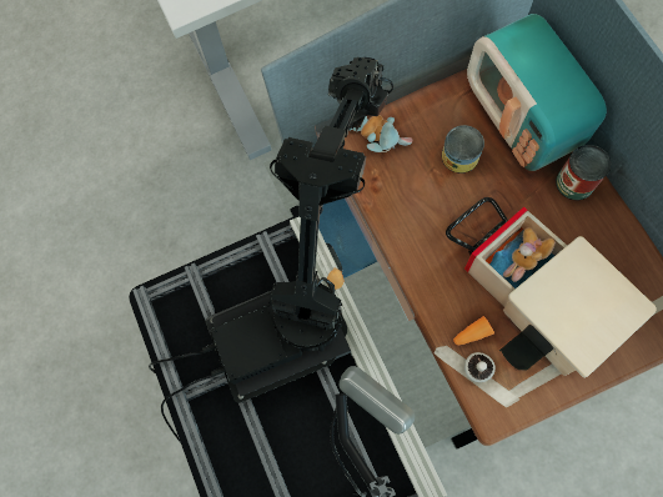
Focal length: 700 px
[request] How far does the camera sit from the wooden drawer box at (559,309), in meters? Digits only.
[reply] 1.1
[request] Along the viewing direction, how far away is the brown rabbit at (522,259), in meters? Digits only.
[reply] 1.1
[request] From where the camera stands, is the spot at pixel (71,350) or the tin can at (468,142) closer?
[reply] tin can at (468,142)
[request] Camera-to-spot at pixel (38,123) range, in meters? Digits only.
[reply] 2.0
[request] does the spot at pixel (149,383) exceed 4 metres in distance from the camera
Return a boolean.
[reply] false
